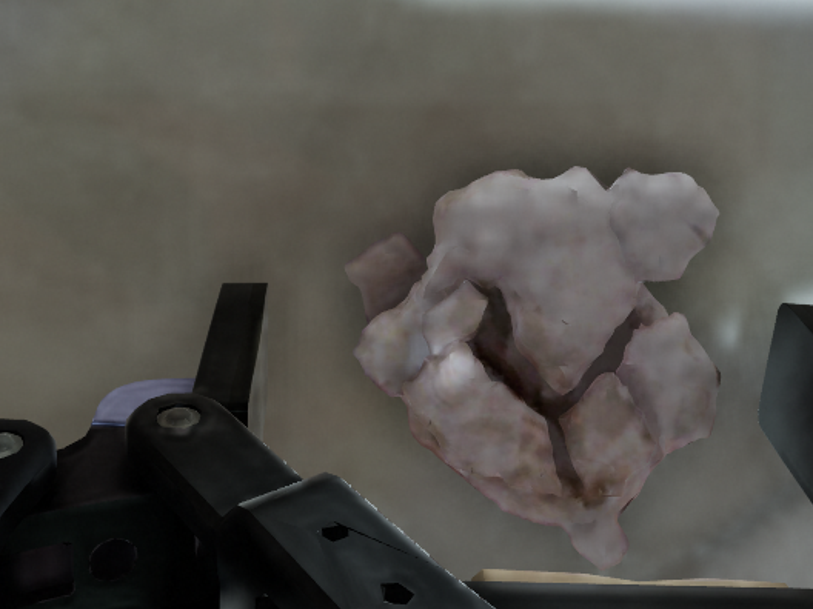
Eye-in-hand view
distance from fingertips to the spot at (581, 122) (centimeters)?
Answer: About 3.5 cm.
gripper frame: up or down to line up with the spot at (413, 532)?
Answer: It's down in the gripper's frame.
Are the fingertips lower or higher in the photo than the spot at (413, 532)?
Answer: In the photo, the fingertips appear higher than the spot at (413, 532).
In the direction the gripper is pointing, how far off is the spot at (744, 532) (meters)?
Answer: 0.006 m in the pointing direction.
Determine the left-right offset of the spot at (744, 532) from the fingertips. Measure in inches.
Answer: Best guess: 1.9 in to the right.
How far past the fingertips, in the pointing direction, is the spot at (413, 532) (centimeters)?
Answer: 0.6 cm from the fingertips.
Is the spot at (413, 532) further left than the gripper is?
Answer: Yes.
